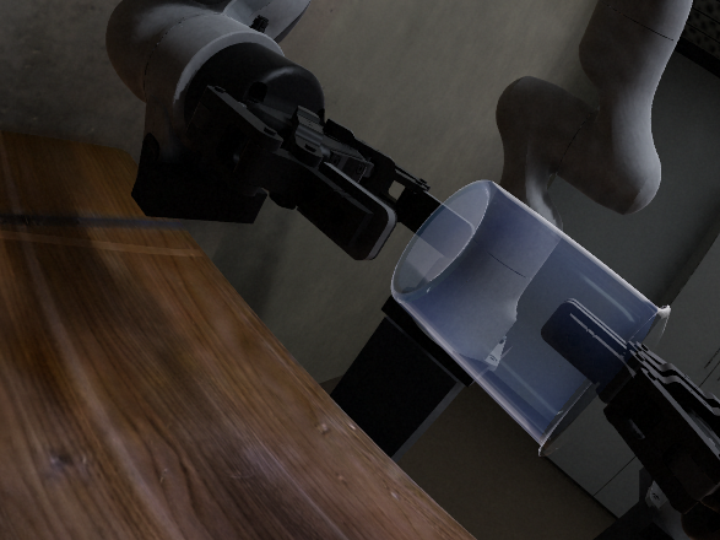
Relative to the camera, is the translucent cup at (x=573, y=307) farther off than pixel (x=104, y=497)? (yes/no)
No
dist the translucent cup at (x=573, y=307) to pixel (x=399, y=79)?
38.9 inches
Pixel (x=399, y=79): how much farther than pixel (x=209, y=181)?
29.2 inches
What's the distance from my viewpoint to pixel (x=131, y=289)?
15.7 inches
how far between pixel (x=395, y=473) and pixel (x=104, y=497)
9.8 inches
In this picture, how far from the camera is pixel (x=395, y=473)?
15.2 inches
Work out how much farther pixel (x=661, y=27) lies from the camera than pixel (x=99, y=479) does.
5.7 inches
